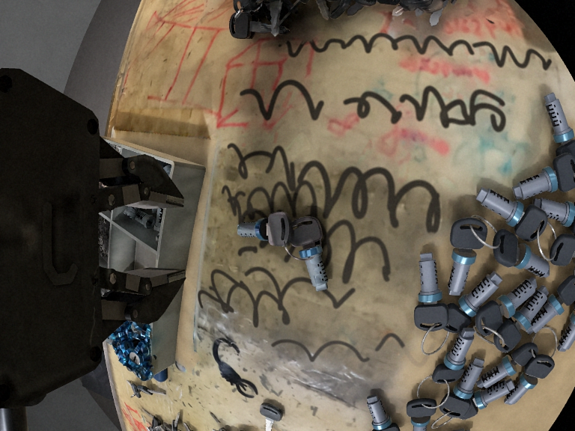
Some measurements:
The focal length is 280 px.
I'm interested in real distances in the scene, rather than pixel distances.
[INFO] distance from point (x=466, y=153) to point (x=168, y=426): 50.5 cm
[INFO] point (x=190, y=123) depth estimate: 26.0 cm
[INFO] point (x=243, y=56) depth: 23.0 cm
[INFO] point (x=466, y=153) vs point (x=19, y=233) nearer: point (x=19, y=233)
